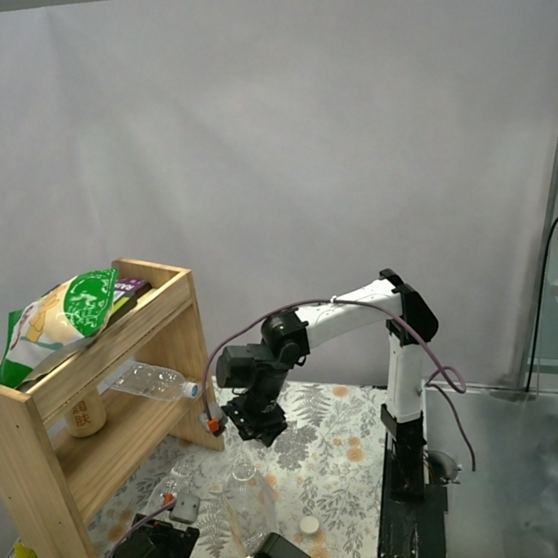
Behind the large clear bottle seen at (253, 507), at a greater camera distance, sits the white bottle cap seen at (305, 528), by 14.0 cm.
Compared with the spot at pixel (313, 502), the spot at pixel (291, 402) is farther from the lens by 27.0 cm.
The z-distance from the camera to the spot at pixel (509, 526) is 104.1 cm.
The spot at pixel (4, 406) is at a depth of 76.9 cm.
